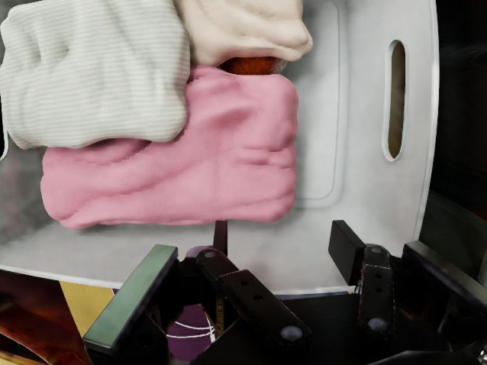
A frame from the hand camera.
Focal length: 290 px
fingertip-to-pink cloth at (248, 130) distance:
10 centimetres
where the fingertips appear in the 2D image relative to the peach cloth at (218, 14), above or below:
below
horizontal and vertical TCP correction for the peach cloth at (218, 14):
left: 4 centimetres and up: 15 centimetres
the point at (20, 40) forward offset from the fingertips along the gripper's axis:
6 centimetres
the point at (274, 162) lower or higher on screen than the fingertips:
higher
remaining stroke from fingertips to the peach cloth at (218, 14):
9 centimetres
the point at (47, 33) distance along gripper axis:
6 centimetres
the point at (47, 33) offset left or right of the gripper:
left: 18 centimetres
